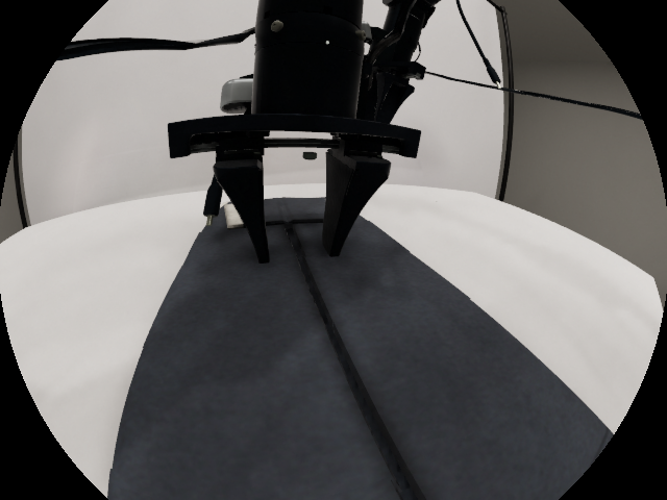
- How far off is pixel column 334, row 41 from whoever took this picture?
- About 7.0 centimetres
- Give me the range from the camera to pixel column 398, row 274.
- About 13.7 centimetres
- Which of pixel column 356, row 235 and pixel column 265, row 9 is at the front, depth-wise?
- Pixel column 265, row 9
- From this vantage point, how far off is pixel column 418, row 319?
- About 9.9 centimetres
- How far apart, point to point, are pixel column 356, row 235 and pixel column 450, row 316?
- About 11.2 centimetres
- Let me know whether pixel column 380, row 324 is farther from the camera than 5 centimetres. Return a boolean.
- True
